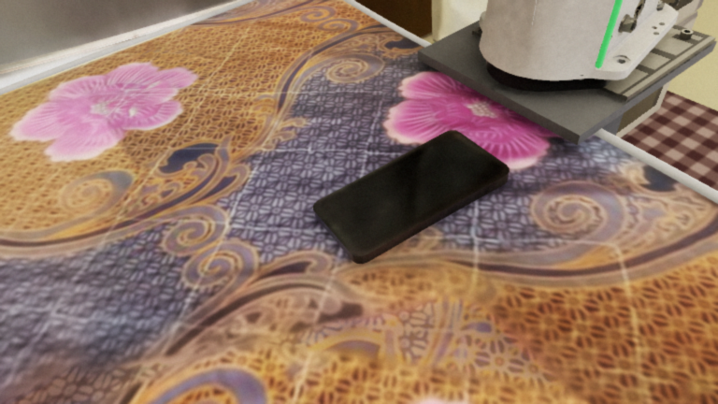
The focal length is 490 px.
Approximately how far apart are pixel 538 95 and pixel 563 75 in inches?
1.38

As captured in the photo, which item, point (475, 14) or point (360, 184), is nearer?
point (360, 184)

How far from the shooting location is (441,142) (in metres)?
0.484

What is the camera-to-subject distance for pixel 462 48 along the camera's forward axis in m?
0.592

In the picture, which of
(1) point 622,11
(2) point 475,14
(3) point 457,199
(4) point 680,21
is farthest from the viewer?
(4) point 680,21

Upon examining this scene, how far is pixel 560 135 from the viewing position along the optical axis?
0.478 m

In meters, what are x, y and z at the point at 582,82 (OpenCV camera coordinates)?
(0.228, -0.121, 0.494)

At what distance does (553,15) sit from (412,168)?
19.2 centimetres

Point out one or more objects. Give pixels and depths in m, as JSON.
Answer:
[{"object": "black phone", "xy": [374, 227], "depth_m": 0.416}]

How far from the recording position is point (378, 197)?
441 mm

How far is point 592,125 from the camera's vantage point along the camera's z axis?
0.467m

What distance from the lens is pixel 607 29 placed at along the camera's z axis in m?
0.449

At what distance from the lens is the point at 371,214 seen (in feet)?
1.401

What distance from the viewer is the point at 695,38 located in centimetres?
54.2

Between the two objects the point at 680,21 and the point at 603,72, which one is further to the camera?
the point at 680,21

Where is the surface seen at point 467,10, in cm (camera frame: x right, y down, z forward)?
(22.7, -39.9, 101.3)

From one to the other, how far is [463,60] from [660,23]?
208 millimetres

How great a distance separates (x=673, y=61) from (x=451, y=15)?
62.0 cm
